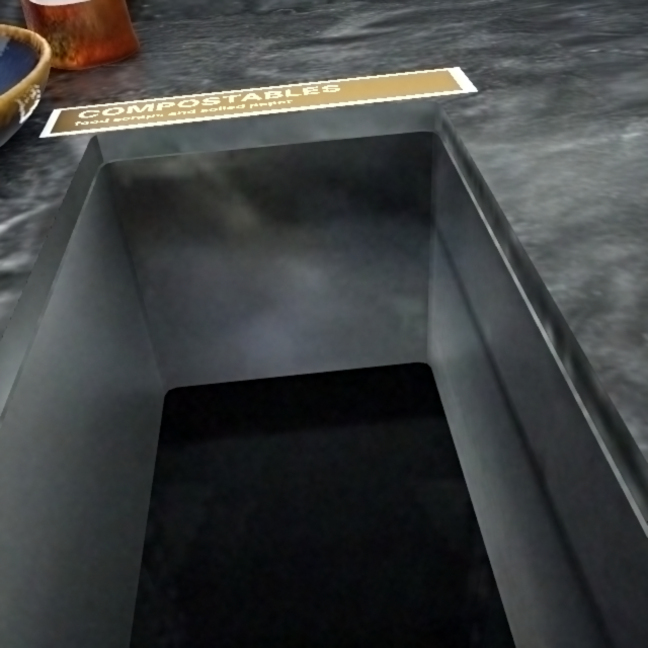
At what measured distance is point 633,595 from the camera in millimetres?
155

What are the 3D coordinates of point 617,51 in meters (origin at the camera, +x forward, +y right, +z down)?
(0.338, 0.138, -0.129)

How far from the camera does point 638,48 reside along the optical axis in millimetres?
339

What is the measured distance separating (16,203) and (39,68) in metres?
0.06

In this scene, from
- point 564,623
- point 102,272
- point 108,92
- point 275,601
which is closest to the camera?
point 564,623

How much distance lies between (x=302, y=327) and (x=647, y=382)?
0.744 ft

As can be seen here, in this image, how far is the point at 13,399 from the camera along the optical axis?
7.59 inches

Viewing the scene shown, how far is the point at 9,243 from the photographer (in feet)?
0.76

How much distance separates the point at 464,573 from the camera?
27.28 inches

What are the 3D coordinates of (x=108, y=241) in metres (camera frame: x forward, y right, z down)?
(0.305, -0.092, -0.035)

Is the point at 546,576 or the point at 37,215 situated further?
the point at 37,215

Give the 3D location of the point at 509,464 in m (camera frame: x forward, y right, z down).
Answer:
(0.246, 0.064, 0.048)

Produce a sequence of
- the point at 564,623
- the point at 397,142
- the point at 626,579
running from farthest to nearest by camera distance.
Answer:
1. the point at 397,142
2. the point at 564,623
3. the point at 626,579

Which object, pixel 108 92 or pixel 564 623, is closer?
pixel 564 623

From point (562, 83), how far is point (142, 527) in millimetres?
265

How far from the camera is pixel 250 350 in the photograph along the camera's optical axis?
37.9 centimetres

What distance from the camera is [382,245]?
0.35 m

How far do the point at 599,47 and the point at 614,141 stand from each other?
4.30 inches

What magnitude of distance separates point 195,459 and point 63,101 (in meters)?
0.33

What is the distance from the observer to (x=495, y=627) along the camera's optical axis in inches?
26.48

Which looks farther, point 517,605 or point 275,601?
point 275,601

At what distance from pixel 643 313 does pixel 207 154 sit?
197 mm

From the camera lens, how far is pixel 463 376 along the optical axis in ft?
1.01
